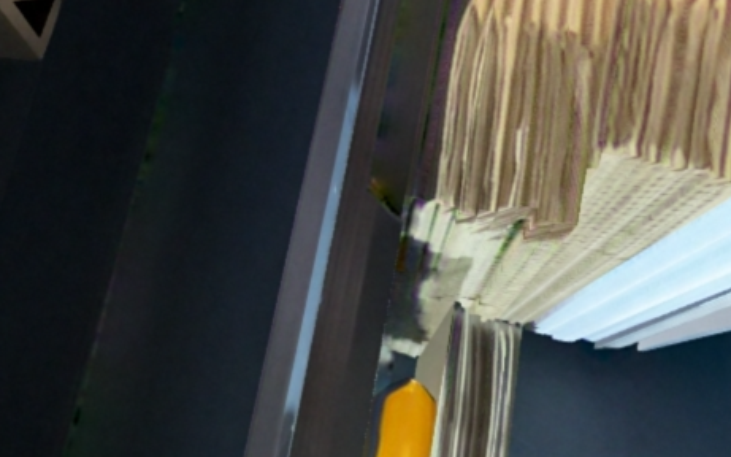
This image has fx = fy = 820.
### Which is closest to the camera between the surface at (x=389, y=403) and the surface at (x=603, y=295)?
The surface at (x=389, y=403) is the nearer one.

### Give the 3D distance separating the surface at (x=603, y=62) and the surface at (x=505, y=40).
I'd say 1 in.

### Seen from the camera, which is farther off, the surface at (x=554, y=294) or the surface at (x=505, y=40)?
The surface at (x=554, y=294) is the more distant one.

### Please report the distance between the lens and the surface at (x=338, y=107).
I'd say 10 in.

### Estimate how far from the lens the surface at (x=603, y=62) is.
It's about 10 in away.

